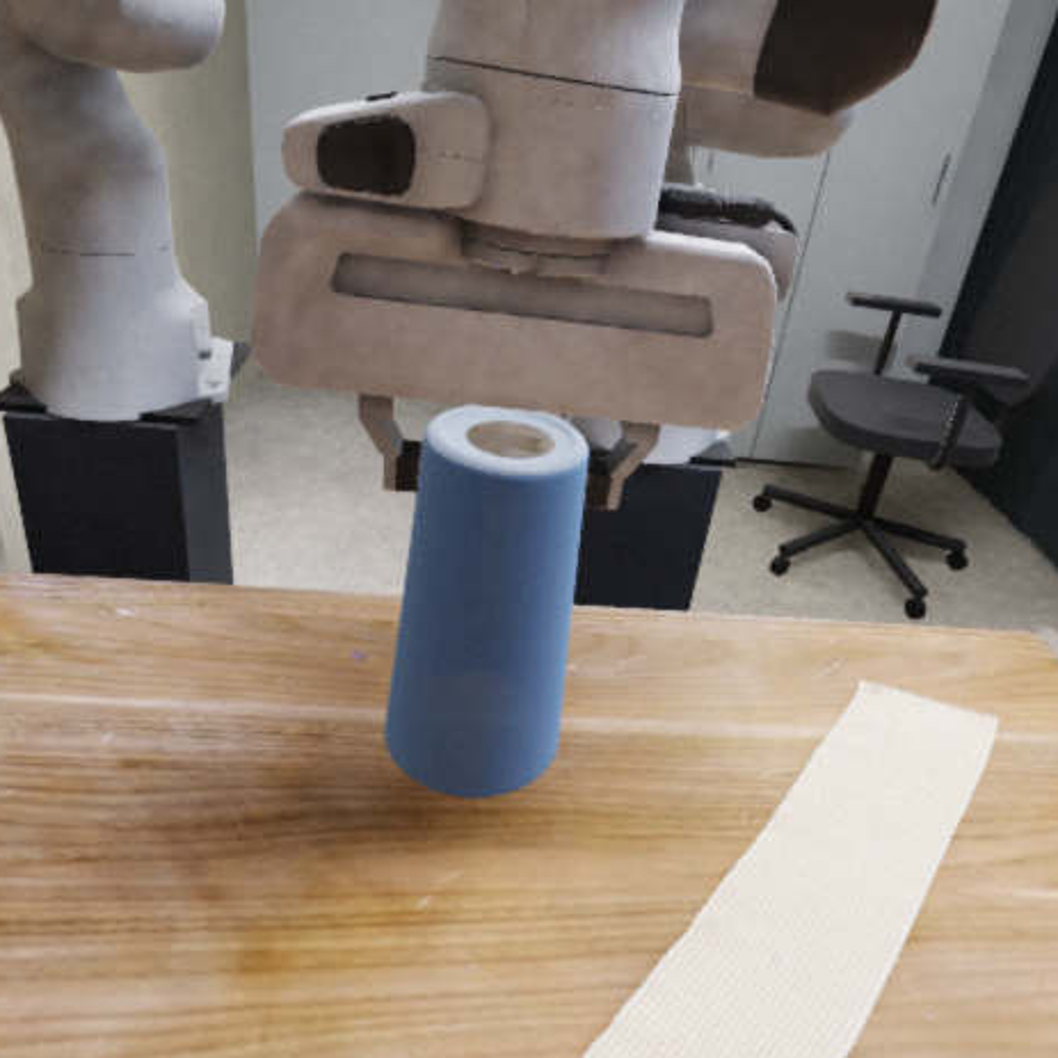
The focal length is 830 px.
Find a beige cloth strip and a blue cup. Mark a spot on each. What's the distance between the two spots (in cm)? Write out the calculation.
Beige cloth strip: pixel (759, 999), depth ≈ 34.0 cm
Blue cup: pixel (465, 704), depth ≈ 36.7 cm
Gap in the image plane ≈ 16.9 cm
Depth gap = 36.7 - 34.0 = 2.7 cm
Straight-line distance = √(gap in the image plane² + depth gap²) = √(16.9² + 2.7²) = 17.1 cm
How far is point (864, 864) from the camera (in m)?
0.408
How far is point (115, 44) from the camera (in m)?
0.578
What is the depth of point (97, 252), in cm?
66.5
